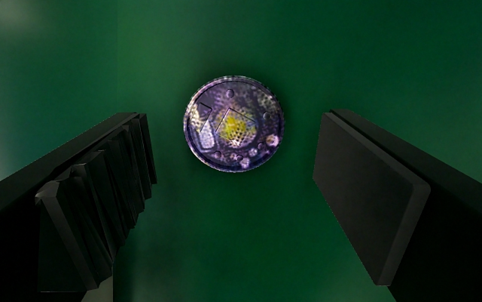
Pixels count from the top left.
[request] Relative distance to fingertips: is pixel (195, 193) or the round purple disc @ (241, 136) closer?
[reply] Pretty sure it's the round purple disc @ (241, 136).
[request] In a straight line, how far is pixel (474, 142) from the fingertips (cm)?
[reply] It's 12.2 cm.
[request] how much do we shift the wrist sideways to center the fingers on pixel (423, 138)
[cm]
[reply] Estimate: 9.3 cm right.
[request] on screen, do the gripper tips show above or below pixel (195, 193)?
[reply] In the picture, the gripper tips are above pixel (195, 193).
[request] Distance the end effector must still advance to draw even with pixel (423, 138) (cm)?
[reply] 2.3 cm along the approach axis.
